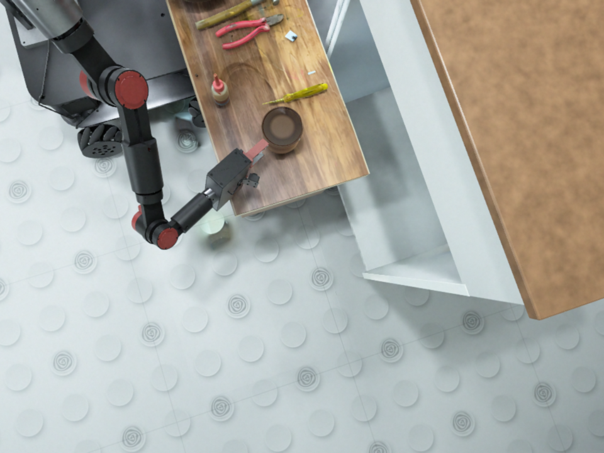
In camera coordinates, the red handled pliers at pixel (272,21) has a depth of ninety centimetres.
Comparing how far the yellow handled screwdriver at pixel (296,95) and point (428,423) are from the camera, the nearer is the yellow handled screwdriver at pixel (296,95).
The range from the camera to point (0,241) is one hundred eighteen centimetres.
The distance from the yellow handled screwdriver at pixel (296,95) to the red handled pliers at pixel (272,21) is twenty-one centimetres.
